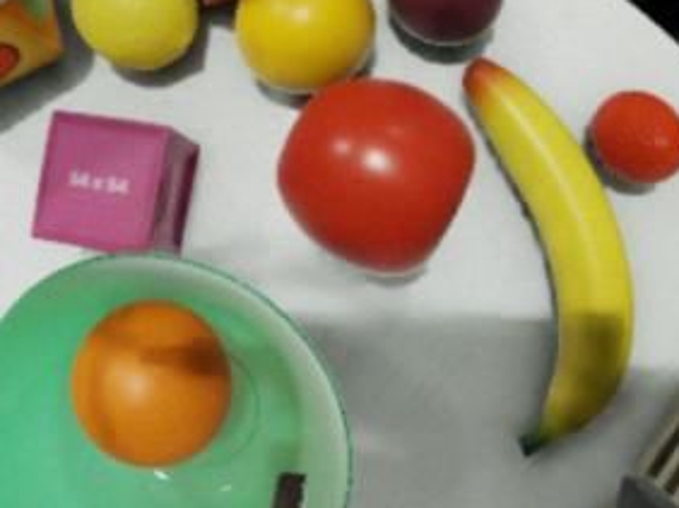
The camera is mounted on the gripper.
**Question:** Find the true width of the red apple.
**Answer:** It's about 6.9 cm across.

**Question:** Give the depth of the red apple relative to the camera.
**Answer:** It's 21.9 cm away.

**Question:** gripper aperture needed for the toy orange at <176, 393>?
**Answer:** About 6.9 cm, judging by the image.

